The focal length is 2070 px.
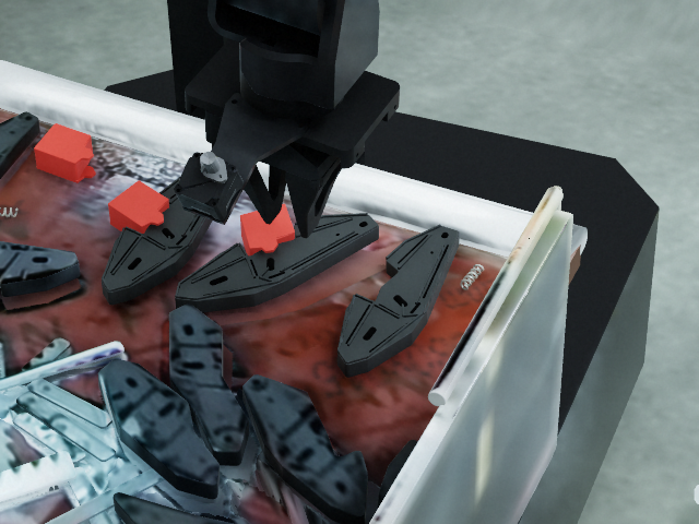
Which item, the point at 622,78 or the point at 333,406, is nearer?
the point at 333,406

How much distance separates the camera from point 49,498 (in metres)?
1.118

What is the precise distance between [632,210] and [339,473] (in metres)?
0.986

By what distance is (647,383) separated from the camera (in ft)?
7.255

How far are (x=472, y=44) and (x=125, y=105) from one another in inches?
54.68

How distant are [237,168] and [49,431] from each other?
19.6 cm

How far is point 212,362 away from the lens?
1.181 m

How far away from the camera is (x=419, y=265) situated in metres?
1.245

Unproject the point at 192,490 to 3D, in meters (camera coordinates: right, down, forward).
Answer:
(-0.084, 0.123, 1.112)

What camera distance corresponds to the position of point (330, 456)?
111.2 cm

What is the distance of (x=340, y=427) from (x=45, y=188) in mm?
292

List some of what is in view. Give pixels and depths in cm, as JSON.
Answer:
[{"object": "toothed strip", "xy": [59, 344], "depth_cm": 121.0}]

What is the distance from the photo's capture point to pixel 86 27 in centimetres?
276.1

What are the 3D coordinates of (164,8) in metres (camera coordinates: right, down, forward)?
(-0.249, -0.342, 2.794)

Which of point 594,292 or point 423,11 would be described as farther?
point 423,11

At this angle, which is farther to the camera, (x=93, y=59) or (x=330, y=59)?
(x=93, y=59)

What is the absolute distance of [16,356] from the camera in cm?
120.6

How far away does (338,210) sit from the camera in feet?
4.285
